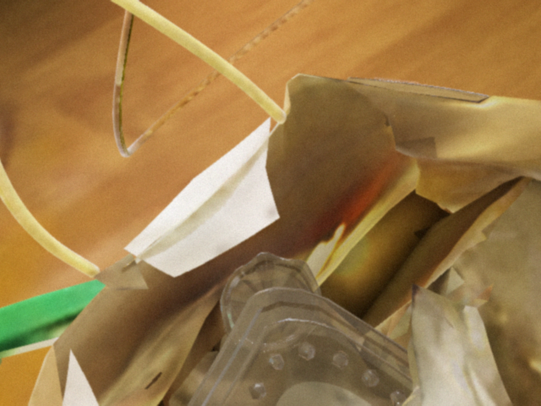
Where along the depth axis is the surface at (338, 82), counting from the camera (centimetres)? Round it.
50
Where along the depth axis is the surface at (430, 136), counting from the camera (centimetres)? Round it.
55
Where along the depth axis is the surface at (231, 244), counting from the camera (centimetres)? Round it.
46
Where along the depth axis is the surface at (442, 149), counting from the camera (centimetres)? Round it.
57
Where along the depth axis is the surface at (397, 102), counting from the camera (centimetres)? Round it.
52
